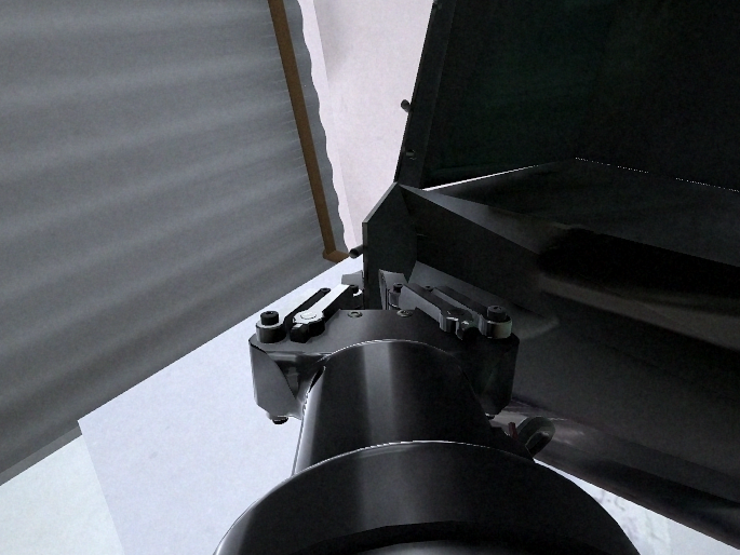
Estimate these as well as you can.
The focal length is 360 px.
depth from camera for point 497,343 Answer: 4.8 inches
Range to point 327,200? Answer: 73.2 inches
Give me the range from the camera to point 124,96. Answer: 45.0 inches
How far does point 224,255 lie from the point of view of this shot? Answer: 60.3 inches
Between point 367,511 and point 406,256, which is nearer the lens? Answer: Point 367,511
